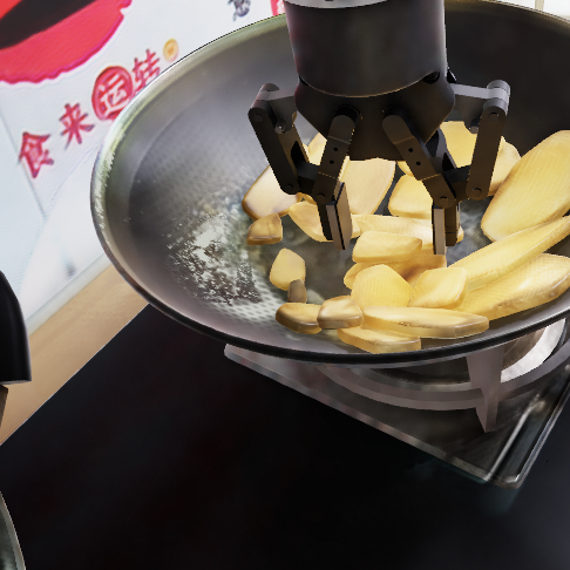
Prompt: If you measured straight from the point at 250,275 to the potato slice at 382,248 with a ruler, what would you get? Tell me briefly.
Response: About 82 mm, straight-line.

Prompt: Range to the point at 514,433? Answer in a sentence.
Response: I'd estimate 460 mm.

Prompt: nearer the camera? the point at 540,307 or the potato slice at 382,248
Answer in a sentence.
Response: The point at 540,307 sits closer.

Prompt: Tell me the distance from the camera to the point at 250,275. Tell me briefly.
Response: Depth: 481 mm.

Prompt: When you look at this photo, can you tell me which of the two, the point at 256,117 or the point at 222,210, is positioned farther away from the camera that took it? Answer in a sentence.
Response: It's the point at 222,210.

